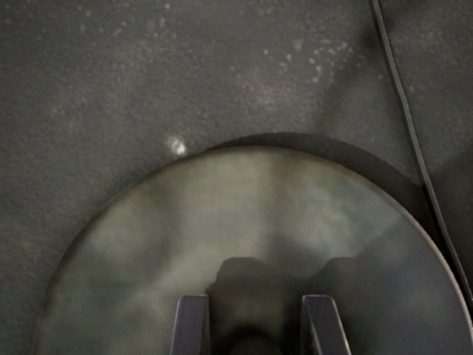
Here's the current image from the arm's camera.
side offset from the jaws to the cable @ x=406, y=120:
right: 5.4 cm
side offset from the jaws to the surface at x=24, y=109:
left: 8.0 cm
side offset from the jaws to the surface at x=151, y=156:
left: 3.4 cm
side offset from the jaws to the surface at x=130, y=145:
left: 4.2 cm
